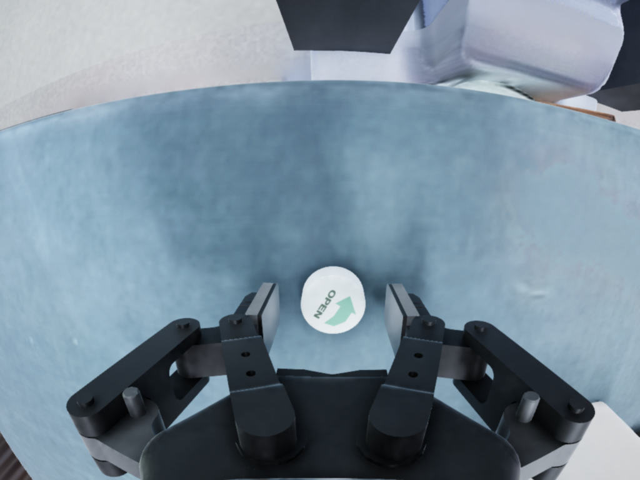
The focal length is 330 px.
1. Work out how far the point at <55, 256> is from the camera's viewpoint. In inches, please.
around 6.9 in
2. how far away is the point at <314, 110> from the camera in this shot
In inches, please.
around 5.9 in
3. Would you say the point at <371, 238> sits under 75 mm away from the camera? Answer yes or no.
no
